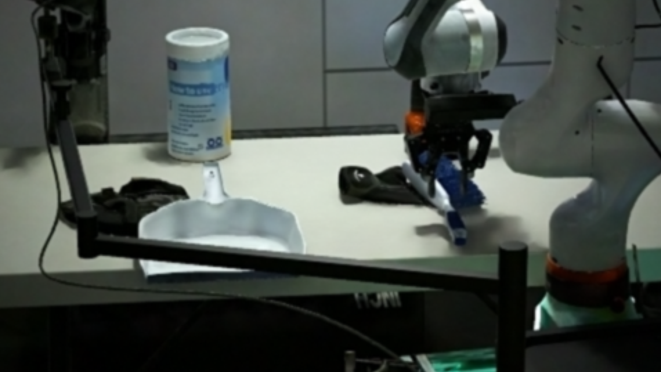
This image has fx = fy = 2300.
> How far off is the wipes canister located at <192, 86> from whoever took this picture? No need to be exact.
3.9 m
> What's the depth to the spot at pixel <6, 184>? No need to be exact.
3.8 m
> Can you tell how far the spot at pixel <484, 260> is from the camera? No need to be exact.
3.5 m
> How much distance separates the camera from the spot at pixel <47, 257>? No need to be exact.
3.5 m
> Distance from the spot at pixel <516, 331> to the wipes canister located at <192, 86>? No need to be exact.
1.3 m
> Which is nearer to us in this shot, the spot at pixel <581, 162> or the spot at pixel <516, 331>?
the spot at pixel <516, 331>
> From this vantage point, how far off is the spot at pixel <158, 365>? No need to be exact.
4.8 m
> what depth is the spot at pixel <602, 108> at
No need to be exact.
3.2 m
